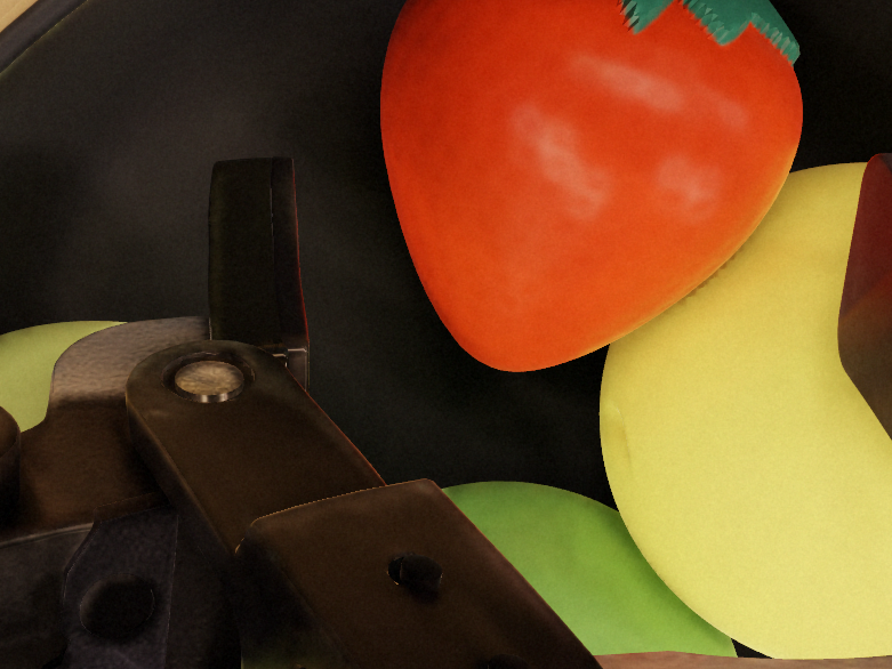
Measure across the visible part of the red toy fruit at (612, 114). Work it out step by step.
Physical span ≈ 4.5 cm
Edges: (390, 189), (799, 53)
Apparent span = √((799 − 390)² + (189 − 53)²) = 431 px
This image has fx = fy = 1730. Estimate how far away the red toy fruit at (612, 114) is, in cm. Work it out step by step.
Depth = focal length × physical span / apparent span = 1730 × 4.5 / 431 = 18.1 cm
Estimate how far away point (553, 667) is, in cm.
8.6
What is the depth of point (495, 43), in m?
0.17
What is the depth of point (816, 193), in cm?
19.1
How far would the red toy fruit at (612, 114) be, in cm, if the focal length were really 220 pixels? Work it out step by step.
Depth = focal length × physical span / apparent span = 220 × 4.5 / 431 = 2.3 cm
